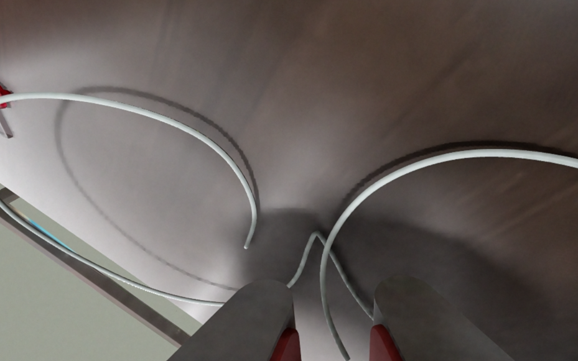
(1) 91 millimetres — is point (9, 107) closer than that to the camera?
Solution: No.
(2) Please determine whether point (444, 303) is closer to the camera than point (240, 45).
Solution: Yes.
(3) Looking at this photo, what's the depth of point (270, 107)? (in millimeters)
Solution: 139 millimetres.
